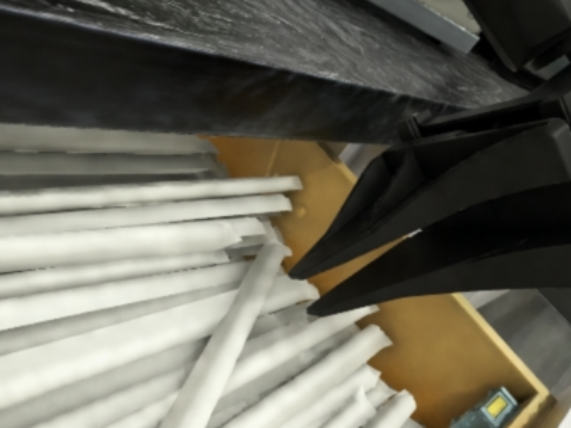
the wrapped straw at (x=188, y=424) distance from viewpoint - 22.2 centimetres
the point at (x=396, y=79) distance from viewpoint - 37.1 centimetres
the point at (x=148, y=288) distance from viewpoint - 29.6 centimetres
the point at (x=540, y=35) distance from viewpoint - 28.8 centimetres
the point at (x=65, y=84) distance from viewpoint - 18.9 centimetres
